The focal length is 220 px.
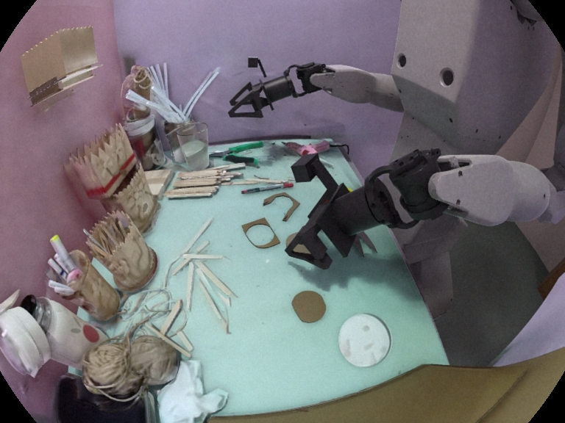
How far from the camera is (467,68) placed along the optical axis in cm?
18.7

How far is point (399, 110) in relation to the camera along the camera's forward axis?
53.8 centimetres

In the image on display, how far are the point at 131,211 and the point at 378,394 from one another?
493mm

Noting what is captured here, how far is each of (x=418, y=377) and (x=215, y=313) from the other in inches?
11.73

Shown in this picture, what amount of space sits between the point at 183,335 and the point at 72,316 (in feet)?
0.55

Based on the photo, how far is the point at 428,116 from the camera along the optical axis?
0.33 m

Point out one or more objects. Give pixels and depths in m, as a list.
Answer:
- tan zigzag-edged container (103, 164): 0.290 m
- beige twine ball (109, 361): 0.171 m
- white round disc (365, 338): 0.274 m

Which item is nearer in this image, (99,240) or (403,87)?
(99,240)

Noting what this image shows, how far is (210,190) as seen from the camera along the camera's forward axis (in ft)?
1.61

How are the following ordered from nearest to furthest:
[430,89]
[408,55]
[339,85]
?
[430,89] → [408,55] → [339,85]

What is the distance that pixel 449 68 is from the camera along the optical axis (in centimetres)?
21.6

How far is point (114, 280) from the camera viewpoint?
0.31 meters

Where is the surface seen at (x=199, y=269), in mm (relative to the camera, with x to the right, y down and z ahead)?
(-141, 98, 351)

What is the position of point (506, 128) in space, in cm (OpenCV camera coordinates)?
(45.0, -16.8, 26.3)

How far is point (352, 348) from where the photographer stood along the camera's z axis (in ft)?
0.86

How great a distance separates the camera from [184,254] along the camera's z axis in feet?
1.22

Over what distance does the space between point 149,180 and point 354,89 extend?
0.57 metres

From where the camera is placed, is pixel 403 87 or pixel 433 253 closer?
pixel 403 87
